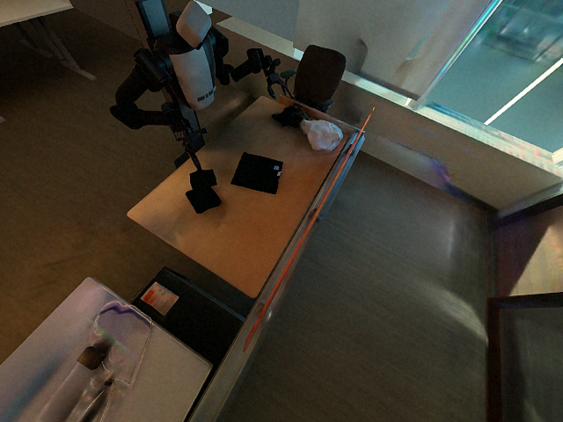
Prompt: Give an estimate of the distance between the office chair located at (319, 71) and the folded towel located at (210, 178). [m]
Response: Around 1.508 m, point to point.

Prompt: How far is the brown block located at (89, 357) away from the black cloth located at (260, 173), in m?
Response: My estimate is 1.230 m.

Prompt: Is the folded towel located at (210, 178) more than 0.8 m from where the picture was taken?
Response: Yes.

Prompt: Order the brown block located at (89, 357) and the office chair located at (319, 71) by distance to the camera: which is closest?
Response: Should be the brown block.

Prompt: The spot at (158, 124) vs the crumpled towel located at (328, 139): is the first one nearer the camera?
Response: Yes.

Prompt: Please tell me the depth of the spot at (384, 250) as seen from the camera. [m]
Response: 2.034 m, roughly.

Prompt: Next, the distance between the spot at (179, 240) and the crumpled towel located at (328, 139). [m]
Response: The distance is about 1.285 m.

